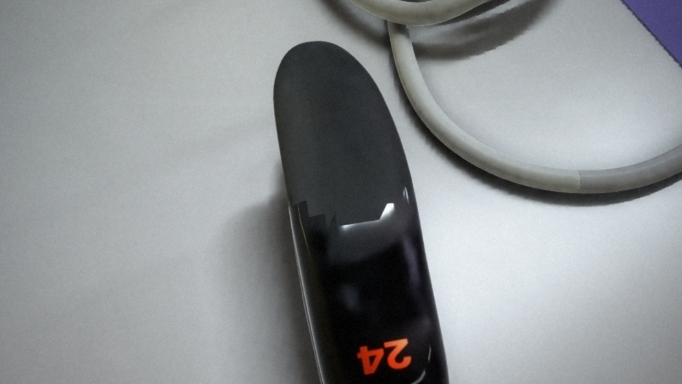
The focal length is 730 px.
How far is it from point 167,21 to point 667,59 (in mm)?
216

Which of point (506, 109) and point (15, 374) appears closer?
point (15, 374)

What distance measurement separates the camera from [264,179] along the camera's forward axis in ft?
0.930

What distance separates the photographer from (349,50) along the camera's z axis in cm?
31.5

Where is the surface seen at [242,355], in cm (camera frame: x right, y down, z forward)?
(-3.4, 5.6, 24.8)

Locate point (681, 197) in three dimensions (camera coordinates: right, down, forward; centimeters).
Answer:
(12.8, 0.2, 27.9)

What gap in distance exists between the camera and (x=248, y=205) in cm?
27.8

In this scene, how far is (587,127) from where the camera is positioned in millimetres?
295

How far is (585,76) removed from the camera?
308 millimetres

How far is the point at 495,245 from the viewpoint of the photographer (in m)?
0.269

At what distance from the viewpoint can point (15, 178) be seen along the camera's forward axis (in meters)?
0.284

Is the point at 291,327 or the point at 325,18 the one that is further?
the point at 325,18

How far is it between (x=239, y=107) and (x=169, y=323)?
0.313 ft

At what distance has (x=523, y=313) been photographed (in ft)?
0.840

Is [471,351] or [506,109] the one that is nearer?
[471,351]

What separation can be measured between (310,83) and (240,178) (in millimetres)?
67

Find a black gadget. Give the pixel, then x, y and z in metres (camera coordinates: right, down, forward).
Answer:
(354,197), at (0.004, 0.002, 0.213)

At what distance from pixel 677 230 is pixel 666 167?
24 mm
